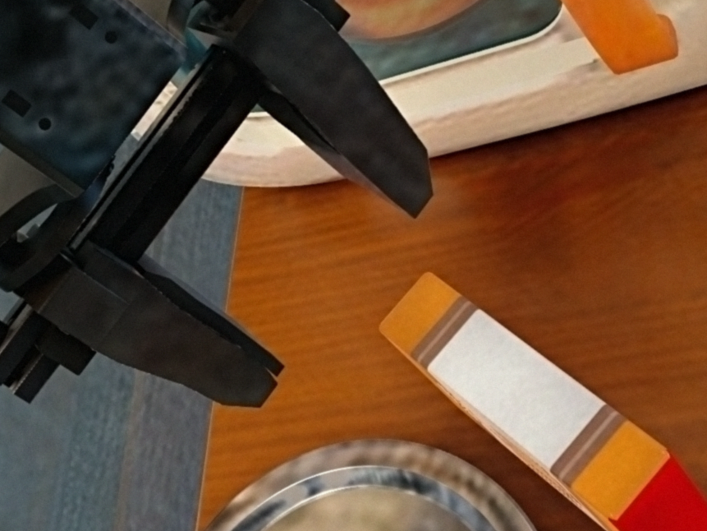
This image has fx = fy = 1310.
> How far into the scene is the point at (474, 91), counting from the camera?
34.2 centimeters
> How do the point at (566, 324) and the point at (418, 166) compare, which is closer to the camera?
the point at (418, 166)
> is the point at (112, 106) more distant from the lens than the point at (681, 417)
no
> How far is the point at (36, 118) from me, looking through this camera?
19.5 centimeters
> 20 centimeters — is the point at (429, 475) closer than that to the camera?
no
> How far from the point at (418, 166) is the point at (429, 475)?
7.6 centimeters
